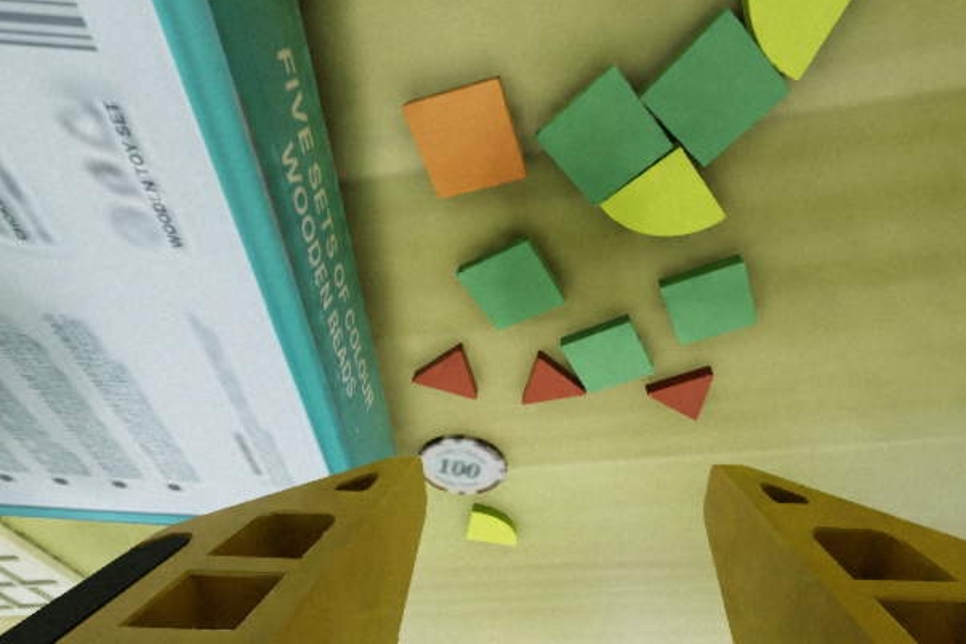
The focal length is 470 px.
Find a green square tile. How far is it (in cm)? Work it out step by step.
Pixel: (724, 101)
Edges: (681, 49), (750, 126)
Span in pixels = sqrt((750 - 681)**2 + (126 - 49)**2) = 103 px
Actual span ~ 2.6 cm
Distance = focal length * actual span / span in pixels = 470 * 2.6 / 103 = 11.9 cm
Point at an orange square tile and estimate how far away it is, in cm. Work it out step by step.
Pixel: (484, 130)
Edges: (450, 88), (479, 188)
Span in pixels = sqrt((479 - 450)**2 + (188 - 88)**2) = 104 px
Actual span ~ 2.6 cm
Distance = focal length * actual span / span in pixels = 470 * 2.6 / 104 = 11.8 cm
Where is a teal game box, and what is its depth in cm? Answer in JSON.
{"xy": [269, 15], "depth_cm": 9.6}
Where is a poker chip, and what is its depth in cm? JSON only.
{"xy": [441, 468], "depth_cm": 20.6}
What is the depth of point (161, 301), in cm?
11.6
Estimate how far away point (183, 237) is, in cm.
10.5
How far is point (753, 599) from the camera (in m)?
0.07
